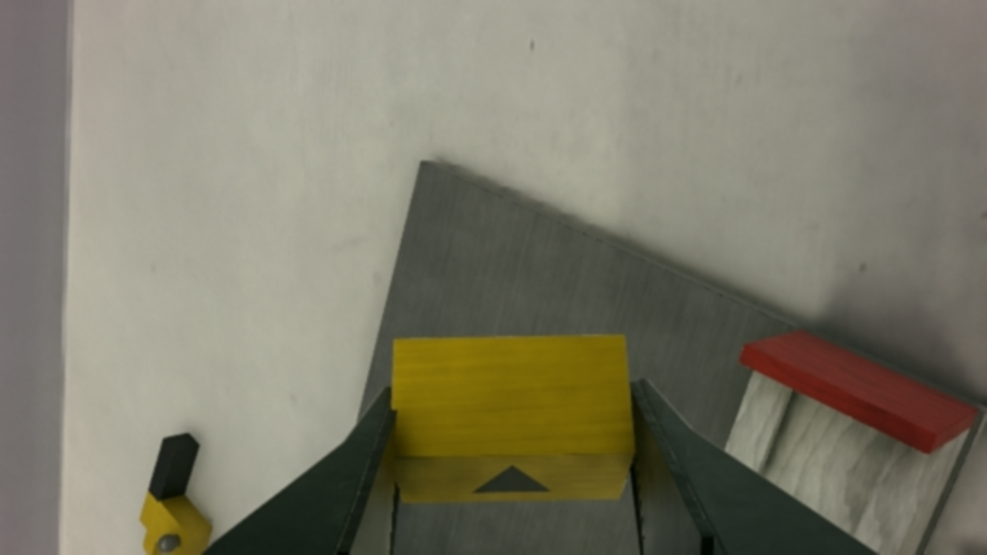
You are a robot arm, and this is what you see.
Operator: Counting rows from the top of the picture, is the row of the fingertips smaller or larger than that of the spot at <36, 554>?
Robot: Smaller
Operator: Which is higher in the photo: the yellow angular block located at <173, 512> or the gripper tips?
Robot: The gripper tips
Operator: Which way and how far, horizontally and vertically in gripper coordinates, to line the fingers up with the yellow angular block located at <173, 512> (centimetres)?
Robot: Left by 17.5 centimetres, down by 18.1 centimetres
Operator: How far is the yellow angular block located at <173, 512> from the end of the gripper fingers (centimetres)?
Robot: Approx. 39.2 centimetres
